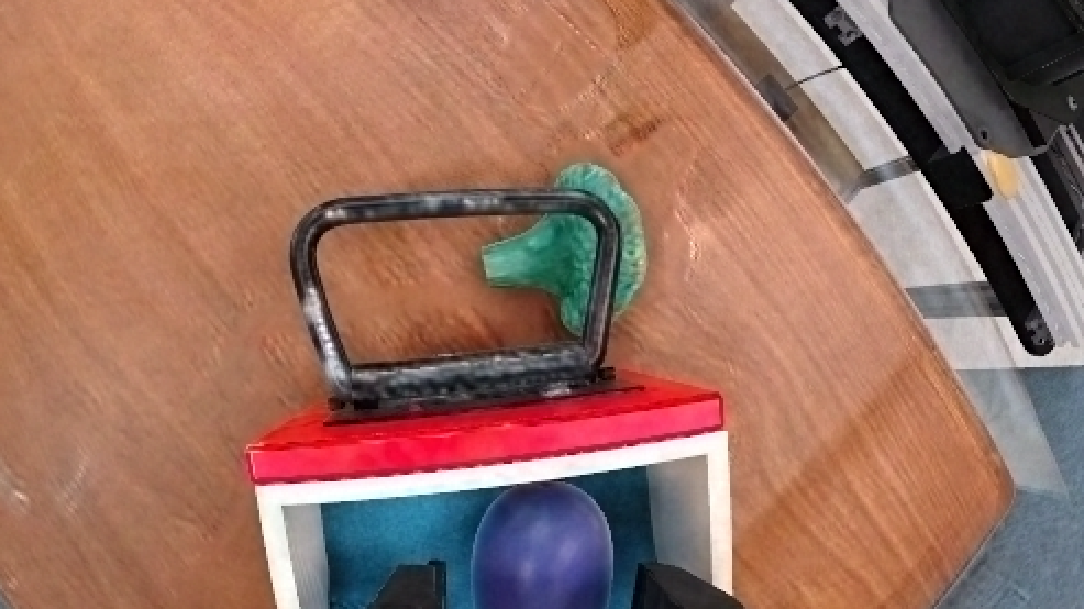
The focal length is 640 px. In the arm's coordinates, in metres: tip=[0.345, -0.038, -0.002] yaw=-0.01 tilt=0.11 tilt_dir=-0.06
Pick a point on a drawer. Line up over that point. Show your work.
Drawer: pixel (421, 399)
Spot straight below the gripper: (528, 562)
Offset right in the picture ≈ -0.032 m
Offset up in the picture ≈ 0.054 m
Picture right, in the arm's axes = (cos(yaw), sin(yaw)) = (cos(-0.01), sin(-0.01)) = (1.000, -0.010)
Picture up, in the arm's axes = (-sin(yaw), cos(yaw)) = (0.010, 1.000)
Move = offset right × picture right + offset up × picture up = -0.032 × (1.000, -0.010) + 0.054 × (0.010, 1.000) = (-0.031, 0.054) m
Goal = tip + move = (0.345, -0.038) + (-0.031, 0.054) = (0.314, 0.016) m
Length of the move = √((-0.031)² + 0.054²) = 0.062 m
Lined up before moving (within 0.02 m)? 0.062 ≥ 0.02, so no
